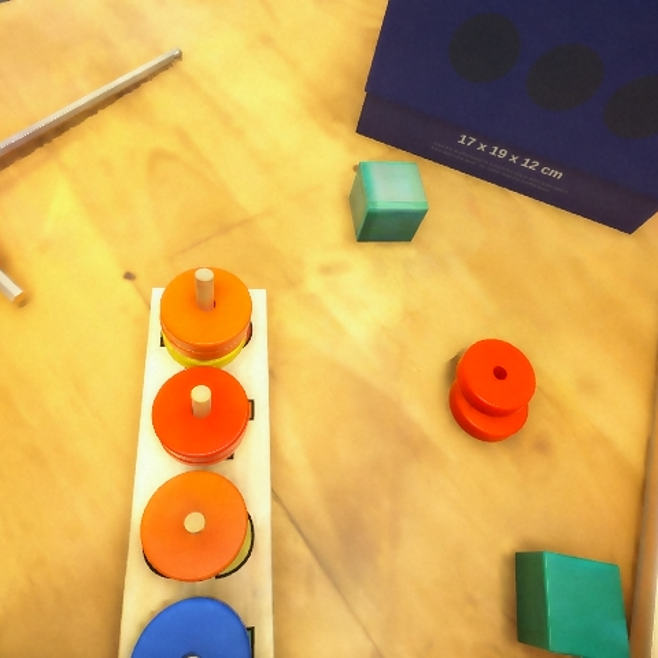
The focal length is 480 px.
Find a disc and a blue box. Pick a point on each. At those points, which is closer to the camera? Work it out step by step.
Disc: pixel (169, 517), depth: about 16.5 cm
Blue box: pixel (428, 130), depth: about 29.0 cm
Comparison: 16.5 < 29.0
Closer: disc
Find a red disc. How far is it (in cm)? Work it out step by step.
Pixel: (512, 381)
Edge pixels: (467, 350), (523, 406)
Span in pixels = sqrt((523 - 467)^2 + (406 - 350)^2) = 79 px
Real span: about 3.5 cm
Depth = focal length * real span / span in pixels = 480 * 3.5 / 79 = 21.3 cm
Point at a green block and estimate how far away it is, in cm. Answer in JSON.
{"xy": [579, 594], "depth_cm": 18.3}
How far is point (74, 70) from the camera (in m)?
0.295
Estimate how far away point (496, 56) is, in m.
0.242
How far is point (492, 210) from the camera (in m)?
0.298
